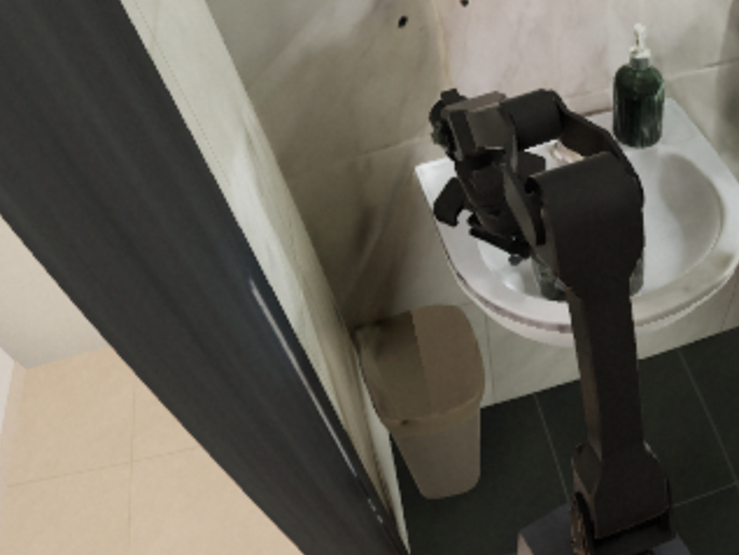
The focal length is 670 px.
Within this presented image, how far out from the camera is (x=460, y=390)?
1366 mm

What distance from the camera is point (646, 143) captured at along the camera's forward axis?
0.91 metres

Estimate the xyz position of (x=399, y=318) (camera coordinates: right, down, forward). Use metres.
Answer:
(0.057, 0.076, 1.249)

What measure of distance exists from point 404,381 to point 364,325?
19.0cm

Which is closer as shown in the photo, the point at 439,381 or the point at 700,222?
the point at 700,222

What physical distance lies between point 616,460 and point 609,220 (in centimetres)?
20.0

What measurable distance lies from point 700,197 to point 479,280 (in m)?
0.37

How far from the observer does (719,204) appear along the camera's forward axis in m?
0.84

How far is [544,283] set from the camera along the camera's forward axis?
922mm

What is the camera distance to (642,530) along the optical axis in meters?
0.53

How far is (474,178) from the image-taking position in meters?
0.68

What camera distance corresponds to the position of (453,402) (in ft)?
4.70

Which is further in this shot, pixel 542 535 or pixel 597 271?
pixel 542 535

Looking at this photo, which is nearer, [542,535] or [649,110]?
[542,535]

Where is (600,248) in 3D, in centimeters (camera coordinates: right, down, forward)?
(15.3, -2.0, 42.4)

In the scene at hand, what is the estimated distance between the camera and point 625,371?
468 mm

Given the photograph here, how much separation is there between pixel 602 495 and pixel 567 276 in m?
0.20
